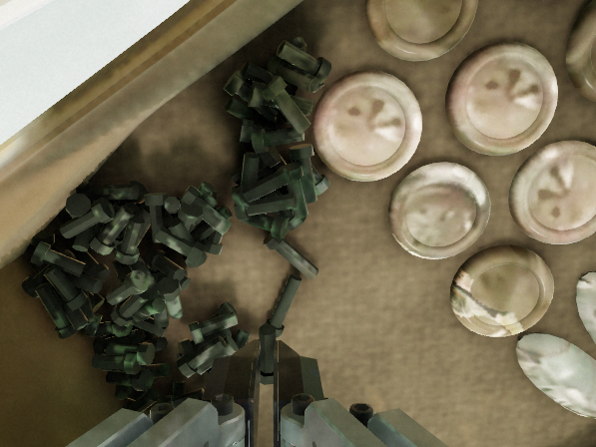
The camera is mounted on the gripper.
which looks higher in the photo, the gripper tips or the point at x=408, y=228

In the photo, the point at x=408, y=228 appears higher than the gripper tips.

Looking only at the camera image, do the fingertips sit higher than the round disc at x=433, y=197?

No.

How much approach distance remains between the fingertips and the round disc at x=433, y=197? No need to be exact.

Something like 3 centimetres.

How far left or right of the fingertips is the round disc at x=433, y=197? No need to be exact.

Around 7 centimetres right.

